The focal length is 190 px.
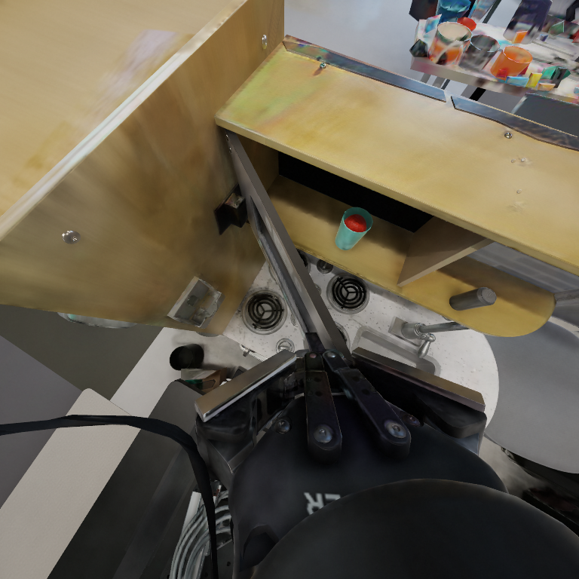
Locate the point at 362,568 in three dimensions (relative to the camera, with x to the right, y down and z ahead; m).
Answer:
(0.010, 0.038, 0.025)

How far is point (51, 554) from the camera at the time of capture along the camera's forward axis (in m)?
0.792

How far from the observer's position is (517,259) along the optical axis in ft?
1.062

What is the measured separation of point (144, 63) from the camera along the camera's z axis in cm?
18.0

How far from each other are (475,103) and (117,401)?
1.541 meters

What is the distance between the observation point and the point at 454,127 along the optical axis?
0.203 m

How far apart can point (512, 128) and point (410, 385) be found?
1.022ft

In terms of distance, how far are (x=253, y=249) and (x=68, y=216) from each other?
347 mm

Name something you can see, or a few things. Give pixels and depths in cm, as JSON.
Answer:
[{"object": "coiled grey cable", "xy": [173, 573], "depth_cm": 25.6}, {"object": "turquoise cup", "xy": [343, 243], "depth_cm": 33.2}, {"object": "faucet", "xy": [455, 325], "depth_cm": 39.4}, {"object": "dark gray cylinder", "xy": [478, 301], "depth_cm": 28.3}]

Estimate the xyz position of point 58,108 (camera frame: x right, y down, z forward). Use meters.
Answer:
(-0.201, -0.158, 0.163)

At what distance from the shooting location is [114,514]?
0.315m

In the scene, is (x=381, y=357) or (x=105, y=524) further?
(x=105, y=524)

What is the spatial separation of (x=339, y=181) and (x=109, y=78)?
0.313 meters

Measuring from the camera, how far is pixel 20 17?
0.195m

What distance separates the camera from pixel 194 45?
15.3cm

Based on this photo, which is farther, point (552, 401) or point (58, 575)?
point (552, 401)

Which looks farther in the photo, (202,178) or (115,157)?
(202,178)

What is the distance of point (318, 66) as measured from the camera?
22.4cm
